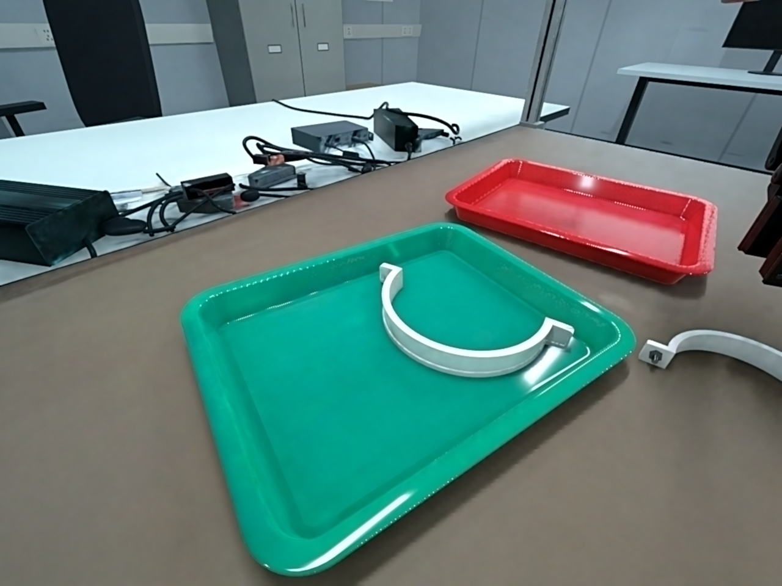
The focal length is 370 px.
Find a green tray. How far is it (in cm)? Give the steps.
Pixel: (333, 367)
Edge pixels: (216, 444), (626, 324)
Size in the image = √((626 - 216)² + (444 - 324)²) = 427 px
True size ≈ 33.5 cm
Depth = focal length · true size / size in the image = 370 · 33.5 / 427 = 29.0 cm
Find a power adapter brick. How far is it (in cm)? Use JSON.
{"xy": [389, 126], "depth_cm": 83.6}
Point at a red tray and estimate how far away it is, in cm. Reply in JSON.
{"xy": [586, 201], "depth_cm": 61.2}
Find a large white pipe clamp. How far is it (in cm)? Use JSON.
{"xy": [437, 361], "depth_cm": 31.0}
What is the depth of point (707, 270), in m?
0.397
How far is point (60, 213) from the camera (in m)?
0.437
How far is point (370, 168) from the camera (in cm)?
71.4
